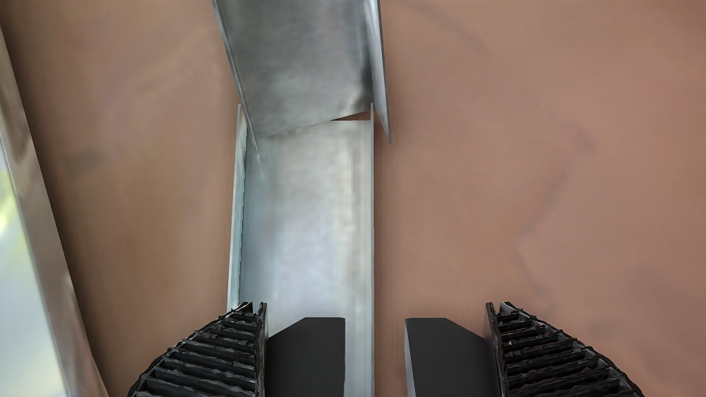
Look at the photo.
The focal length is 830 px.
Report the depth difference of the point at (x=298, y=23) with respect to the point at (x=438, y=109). About -3.1 centimeters.
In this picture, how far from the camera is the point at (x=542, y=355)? It's 15.6 centimeters away.
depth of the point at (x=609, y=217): I'd estimate 21.6 centimeters.
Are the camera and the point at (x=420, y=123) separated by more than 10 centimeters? yes
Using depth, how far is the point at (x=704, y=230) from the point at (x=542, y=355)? Somewhere around 8.3 centimeters.
